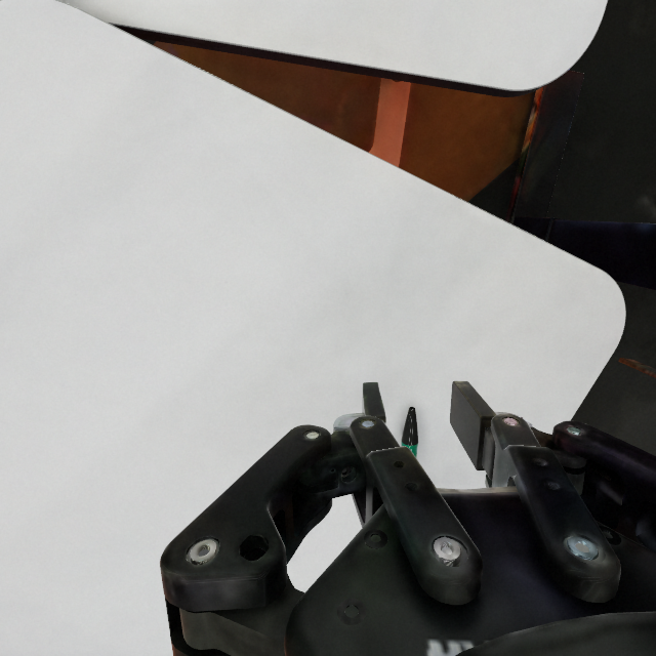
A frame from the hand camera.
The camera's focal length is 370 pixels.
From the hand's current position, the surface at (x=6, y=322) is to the left.
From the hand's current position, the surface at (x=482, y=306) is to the right.
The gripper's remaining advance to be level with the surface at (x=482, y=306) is 4.8 cm.
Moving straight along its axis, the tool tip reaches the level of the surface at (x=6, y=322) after 3.1 cm.
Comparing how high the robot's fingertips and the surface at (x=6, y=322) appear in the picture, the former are lower.
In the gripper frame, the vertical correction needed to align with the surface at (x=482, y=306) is 3.5 cm up.
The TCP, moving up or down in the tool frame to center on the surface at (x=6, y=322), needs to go 3.2 cm up.
